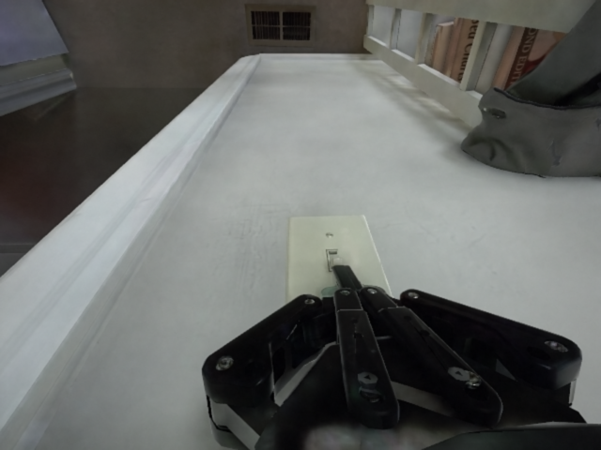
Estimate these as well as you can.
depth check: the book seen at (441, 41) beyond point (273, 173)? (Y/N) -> Y
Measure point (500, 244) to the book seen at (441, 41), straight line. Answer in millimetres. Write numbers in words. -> five hundred sixty-four millimetres
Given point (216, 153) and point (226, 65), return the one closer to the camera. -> point (216, 153)
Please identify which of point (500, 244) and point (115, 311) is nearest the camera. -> point (115, 311)
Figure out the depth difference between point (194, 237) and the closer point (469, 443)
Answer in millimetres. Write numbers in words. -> two hundred one millimetres
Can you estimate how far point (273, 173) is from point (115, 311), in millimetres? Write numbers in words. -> two hundred nineteen millimetres
